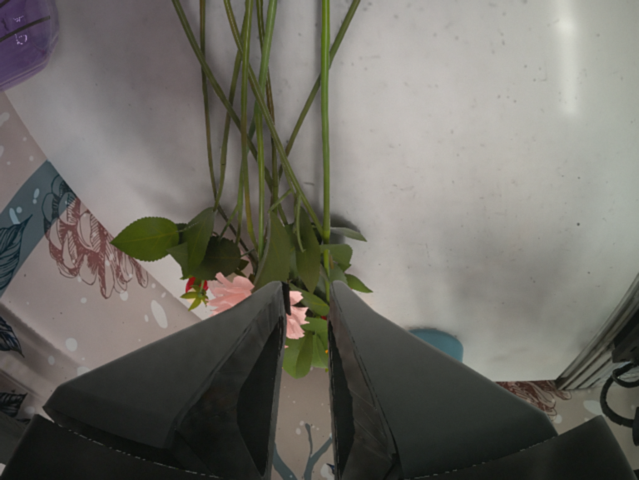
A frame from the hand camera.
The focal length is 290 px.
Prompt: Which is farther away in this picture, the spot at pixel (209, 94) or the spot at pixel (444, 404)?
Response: spot at pixel (209, 94)

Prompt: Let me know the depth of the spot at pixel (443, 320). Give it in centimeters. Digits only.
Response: 29.2

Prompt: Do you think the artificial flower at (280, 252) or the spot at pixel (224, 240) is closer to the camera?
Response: artificial flower at (280, 252)

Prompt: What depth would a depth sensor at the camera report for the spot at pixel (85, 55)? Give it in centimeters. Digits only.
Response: 15.7

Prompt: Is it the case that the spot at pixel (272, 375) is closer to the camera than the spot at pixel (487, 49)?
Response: yes

